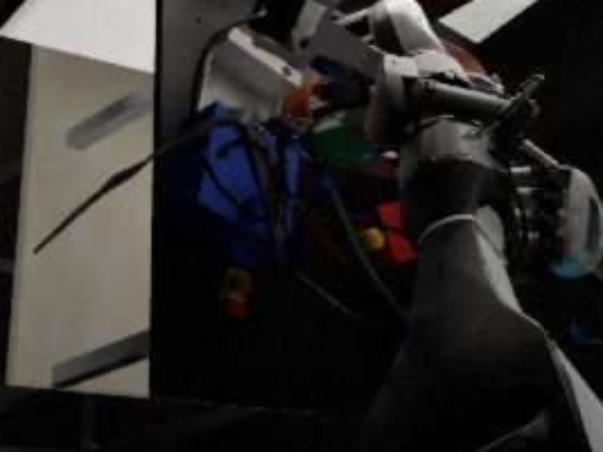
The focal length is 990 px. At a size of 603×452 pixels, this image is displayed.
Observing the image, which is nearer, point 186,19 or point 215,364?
point 215,364

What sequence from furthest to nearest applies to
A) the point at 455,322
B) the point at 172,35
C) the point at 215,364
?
the point at 172,35, the point at 215,364, the point at 455,322

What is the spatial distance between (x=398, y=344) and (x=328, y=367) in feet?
0.344

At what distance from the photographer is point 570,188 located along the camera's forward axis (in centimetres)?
82.1

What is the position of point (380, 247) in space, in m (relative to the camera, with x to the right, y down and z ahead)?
(0.073, 0.020, 0.913)

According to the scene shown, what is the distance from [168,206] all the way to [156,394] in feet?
0.474

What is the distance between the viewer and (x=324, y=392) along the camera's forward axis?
88.5 cm

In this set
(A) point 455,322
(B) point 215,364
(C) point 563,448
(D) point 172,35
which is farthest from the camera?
(D) point 172,35

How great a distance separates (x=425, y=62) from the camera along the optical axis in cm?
61.3

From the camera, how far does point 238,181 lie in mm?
815

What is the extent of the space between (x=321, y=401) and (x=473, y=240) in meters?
0.479

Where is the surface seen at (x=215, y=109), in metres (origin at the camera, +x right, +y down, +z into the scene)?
(-0.069, -0.096, 0.824)

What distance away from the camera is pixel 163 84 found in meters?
0.857

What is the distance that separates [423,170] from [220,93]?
0.443 metres

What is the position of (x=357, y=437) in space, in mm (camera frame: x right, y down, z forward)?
(21, 75, 362)

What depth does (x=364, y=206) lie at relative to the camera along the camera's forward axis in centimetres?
100.1

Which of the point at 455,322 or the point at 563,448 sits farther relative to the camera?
the point at 455,322

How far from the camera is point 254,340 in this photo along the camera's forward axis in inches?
33.27

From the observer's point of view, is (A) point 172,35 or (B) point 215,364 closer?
(B) point 215,364

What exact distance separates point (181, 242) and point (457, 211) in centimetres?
40.5

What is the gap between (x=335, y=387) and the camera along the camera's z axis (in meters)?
0.896

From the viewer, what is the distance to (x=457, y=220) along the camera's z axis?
0.443m

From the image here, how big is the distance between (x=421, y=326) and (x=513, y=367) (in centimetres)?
6.8
